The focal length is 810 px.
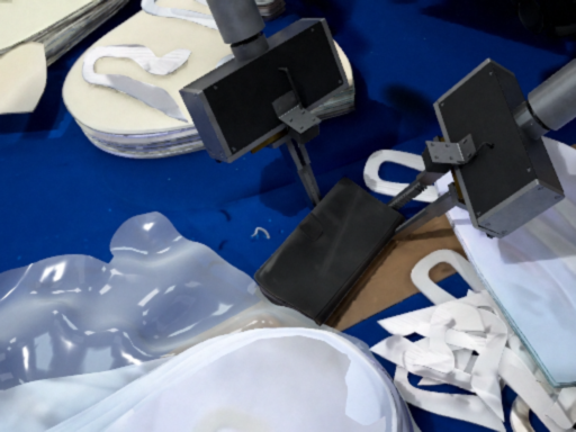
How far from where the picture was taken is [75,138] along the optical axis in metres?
0.97

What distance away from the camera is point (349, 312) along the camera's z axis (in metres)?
0.83

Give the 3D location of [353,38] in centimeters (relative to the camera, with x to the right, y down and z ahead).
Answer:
(8.7, -23.3, 106.5)

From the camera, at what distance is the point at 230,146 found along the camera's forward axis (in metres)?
0.78

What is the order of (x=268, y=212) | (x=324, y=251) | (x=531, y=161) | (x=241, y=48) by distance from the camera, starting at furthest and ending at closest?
(x=268, y=212) > (x=324, y=251) > (x=241, y=48) > (x=531, y=161)

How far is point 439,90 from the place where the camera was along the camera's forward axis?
101.0cm

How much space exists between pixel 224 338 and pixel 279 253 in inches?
5.09

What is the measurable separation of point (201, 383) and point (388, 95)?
47.2cm

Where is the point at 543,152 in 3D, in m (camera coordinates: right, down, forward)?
(0.242, -0.060, 0.766)

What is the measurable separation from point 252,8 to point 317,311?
0.30 m

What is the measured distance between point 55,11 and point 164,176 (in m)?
0.27

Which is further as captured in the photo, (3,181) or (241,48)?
(3,181)

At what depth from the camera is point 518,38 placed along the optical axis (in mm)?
1063

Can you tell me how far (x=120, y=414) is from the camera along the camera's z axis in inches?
27.33

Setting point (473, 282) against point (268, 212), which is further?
point (268, 212)

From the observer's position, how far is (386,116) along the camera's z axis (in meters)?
0.98

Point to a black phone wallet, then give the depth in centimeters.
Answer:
(324, 271), 82.6 centimeters

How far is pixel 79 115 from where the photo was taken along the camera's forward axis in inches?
36.66
